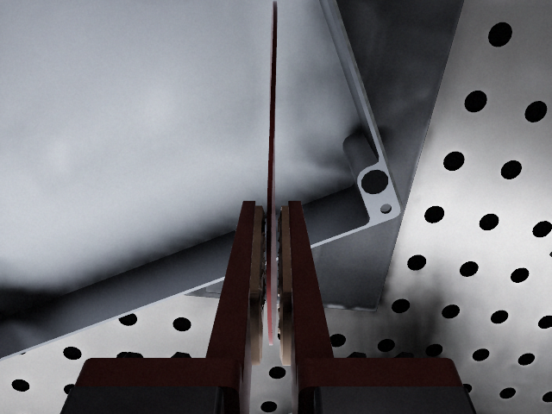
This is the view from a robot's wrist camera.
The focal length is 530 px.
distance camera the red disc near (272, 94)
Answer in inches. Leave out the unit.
5.4
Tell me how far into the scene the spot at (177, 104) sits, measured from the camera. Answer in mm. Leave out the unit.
255
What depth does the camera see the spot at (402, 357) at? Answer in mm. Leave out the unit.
87
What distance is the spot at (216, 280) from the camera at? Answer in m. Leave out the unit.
0.258
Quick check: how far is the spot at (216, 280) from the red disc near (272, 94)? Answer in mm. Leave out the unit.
141
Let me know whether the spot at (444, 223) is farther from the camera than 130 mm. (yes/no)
Yes
